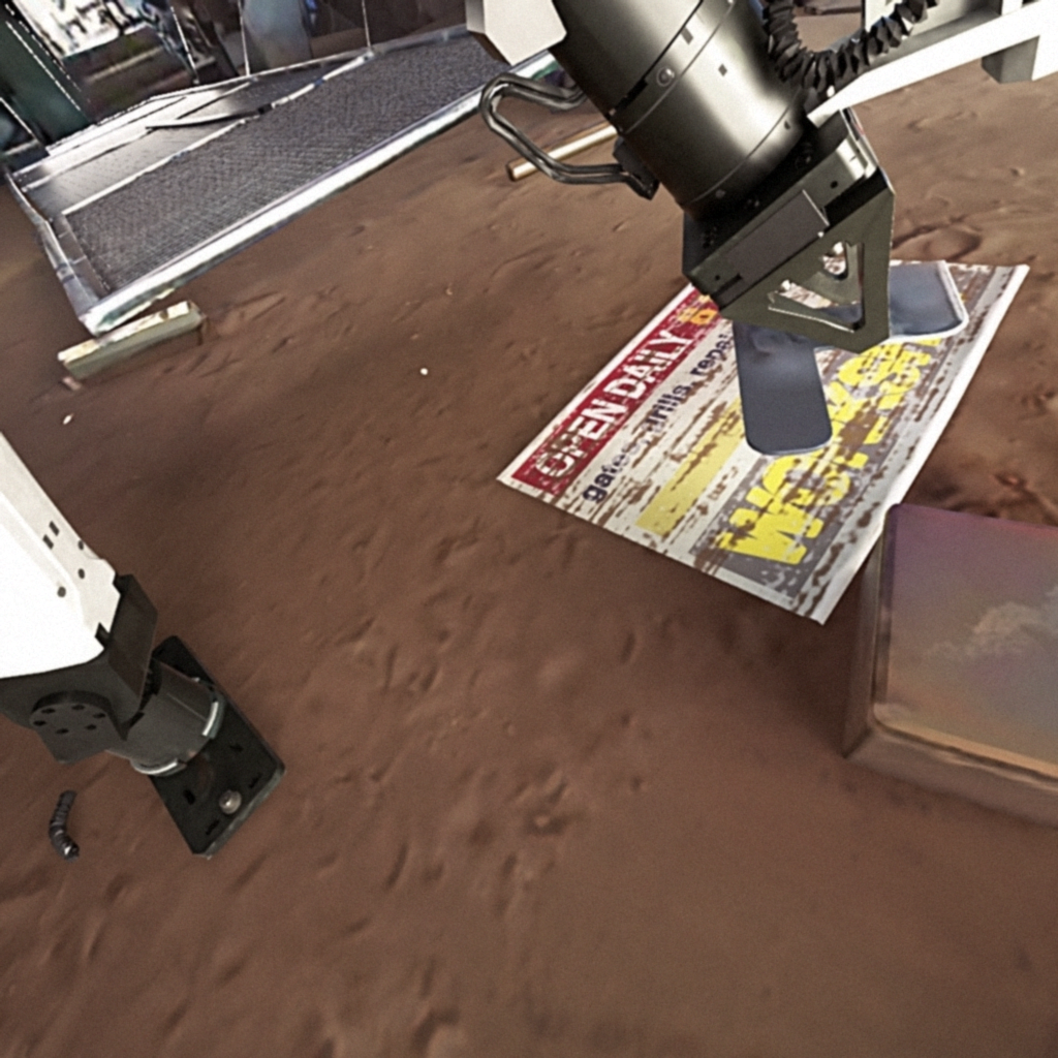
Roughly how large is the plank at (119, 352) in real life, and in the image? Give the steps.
Actual span: about 26.2 cm
Opposite edges: (71, 372), (208, 317)
Span in the image = sqrt((208 - 71)^2 + (372 - 317)^2) = 148 px
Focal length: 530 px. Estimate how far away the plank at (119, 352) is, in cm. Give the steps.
Depth = focal length * actual span / span in the image = 530 * 26.2 / 148 = 93.8 cm
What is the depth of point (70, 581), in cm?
27.4
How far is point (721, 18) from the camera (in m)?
0.170
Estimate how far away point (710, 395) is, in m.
0.495
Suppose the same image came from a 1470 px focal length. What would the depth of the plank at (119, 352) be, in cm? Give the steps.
Depth = focal length * actual span / span in the image = 1470 * 26.2 / 148 = 260.2 cm
